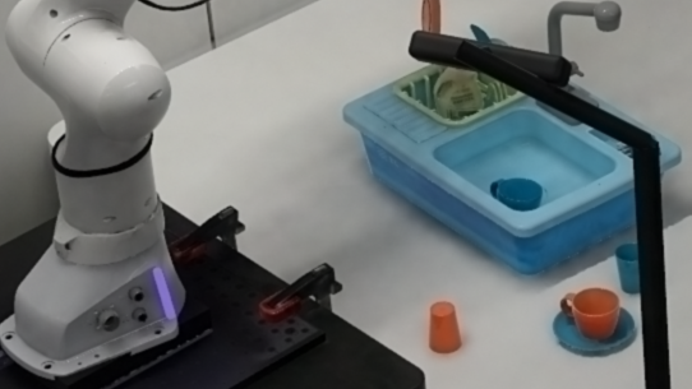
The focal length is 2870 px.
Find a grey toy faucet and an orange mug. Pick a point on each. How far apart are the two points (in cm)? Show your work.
Grey toy faucet: at (608, 19), depth ~ 357.8 cm
Orange mug: at (600, 324), depth ~ 344.7 cm
Gap in the image plane ~ 36.7 cm
Depth gap = 357.8 - 344.7 = 13.1 cm
Straight-line distance = sqrt(gap in the image plane**2 + depth gap**2) = sqrt(36.7**2 + 13.1**2) = 39.0 cm
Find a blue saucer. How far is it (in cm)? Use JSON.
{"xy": [568, 330], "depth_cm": 348.9}
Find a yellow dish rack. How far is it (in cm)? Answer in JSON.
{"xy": [493, 88], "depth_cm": 383.1}
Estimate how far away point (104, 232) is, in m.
3.239
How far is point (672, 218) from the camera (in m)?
3.681
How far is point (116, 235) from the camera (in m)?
3.238
